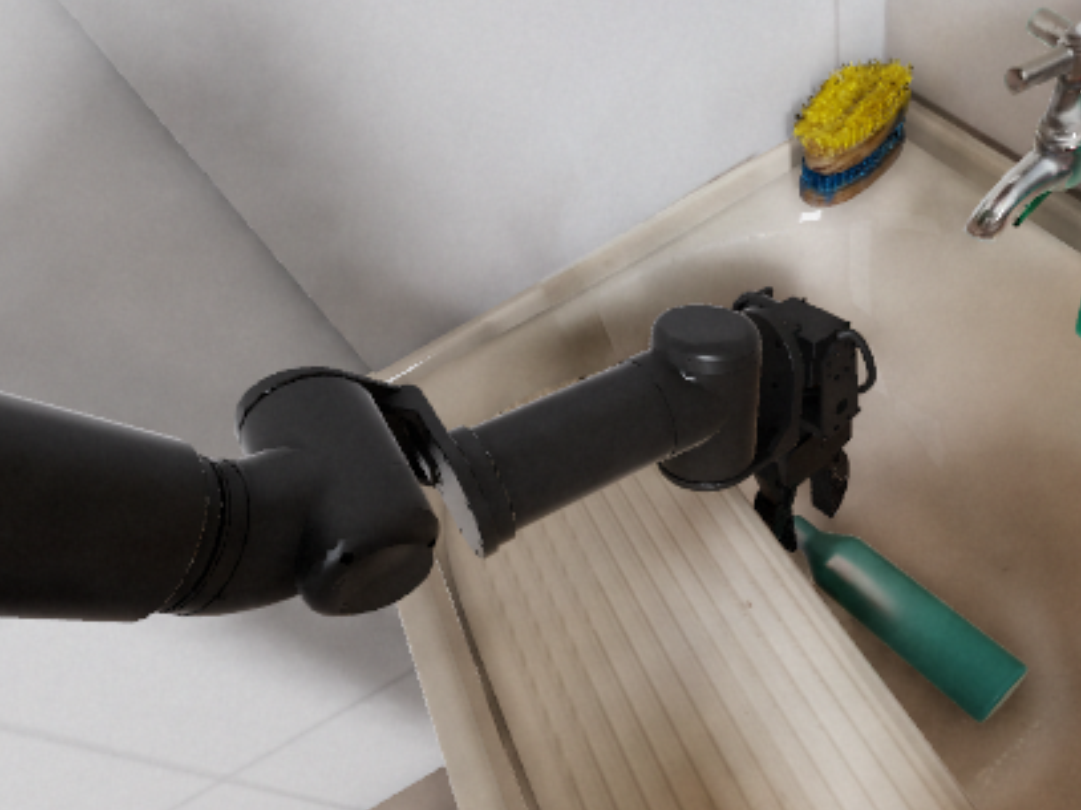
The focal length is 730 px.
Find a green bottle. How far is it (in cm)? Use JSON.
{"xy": [960, 673], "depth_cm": 60.2}
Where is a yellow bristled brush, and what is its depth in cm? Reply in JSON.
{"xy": [880, 96], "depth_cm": 62.4}
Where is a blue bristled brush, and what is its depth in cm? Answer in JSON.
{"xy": [872, 165], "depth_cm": 66.0}
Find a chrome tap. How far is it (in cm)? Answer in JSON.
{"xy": [1063, 147], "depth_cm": 32.7}
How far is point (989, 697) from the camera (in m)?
0.586
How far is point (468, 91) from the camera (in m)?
0.539
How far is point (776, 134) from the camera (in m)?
0.690
